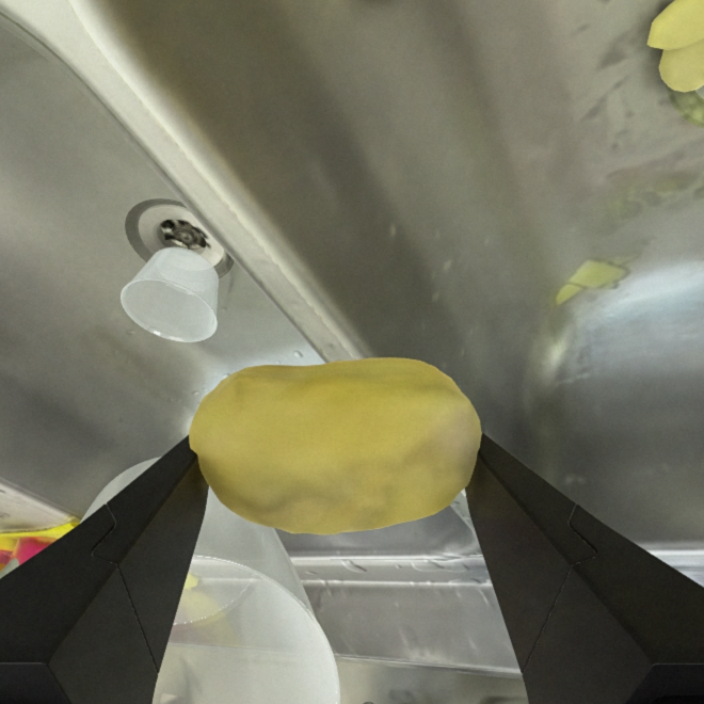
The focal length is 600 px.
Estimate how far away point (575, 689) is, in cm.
9.7
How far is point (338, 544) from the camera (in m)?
0.472
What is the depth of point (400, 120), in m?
0.277
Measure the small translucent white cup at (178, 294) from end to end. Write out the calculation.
Physical span ≈ 6.5 cm
Endpoints: (121, 293), (217, 295)
Span in pixels = √((217 − 121)² + (295 − 293)²) = 96 px
